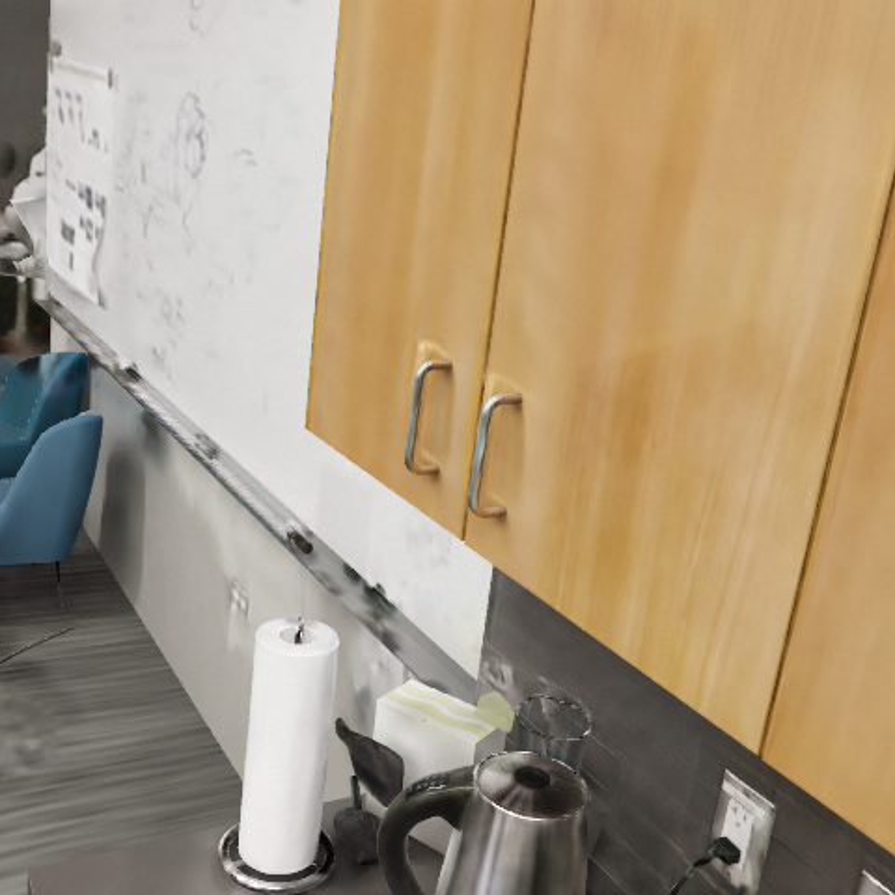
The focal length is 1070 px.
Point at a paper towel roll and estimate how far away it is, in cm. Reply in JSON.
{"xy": [301, 722], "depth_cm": 118.3}
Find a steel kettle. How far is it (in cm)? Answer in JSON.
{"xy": [560, 819], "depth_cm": 102.6}
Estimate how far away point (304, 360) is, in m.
2.319
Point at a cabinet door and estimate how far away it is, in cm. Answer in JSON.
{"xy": [440, 120], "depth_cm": 93.6}
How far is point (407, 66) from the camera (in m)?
0.982
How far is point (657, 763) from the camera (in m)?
1.168
